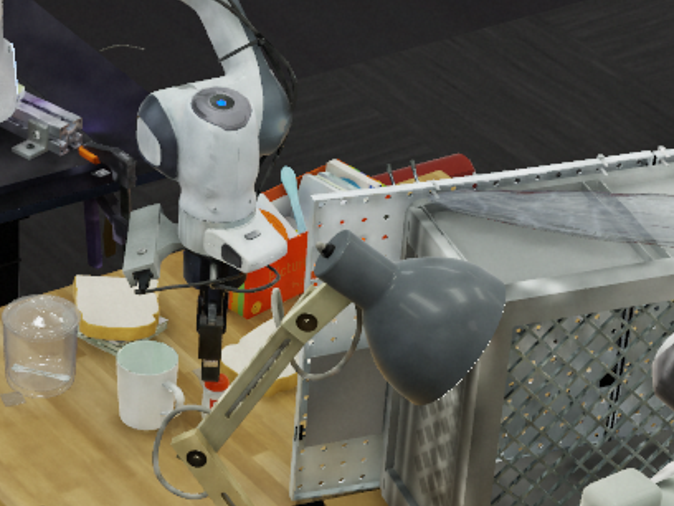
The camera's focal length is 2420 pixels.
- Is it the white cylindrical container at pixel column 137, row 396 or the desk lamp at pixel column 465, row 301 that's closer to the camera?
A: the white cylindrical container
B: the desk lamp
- B
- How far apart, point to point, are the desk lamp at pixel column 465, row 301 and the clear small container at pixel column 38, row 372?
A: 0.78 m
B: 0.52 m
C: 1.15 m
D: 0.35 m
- A
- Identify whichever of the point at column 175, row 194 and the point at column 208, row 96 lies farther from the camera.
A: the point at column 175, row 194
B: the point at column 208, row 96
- A
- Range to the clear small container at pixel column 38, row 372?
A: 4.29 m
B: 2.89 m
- B
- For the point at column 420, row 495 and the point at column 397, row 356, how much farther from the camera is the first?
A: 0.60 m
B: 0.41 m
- B
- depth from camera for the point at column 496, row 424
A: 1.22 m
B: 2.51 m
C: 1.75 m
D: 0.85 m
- B
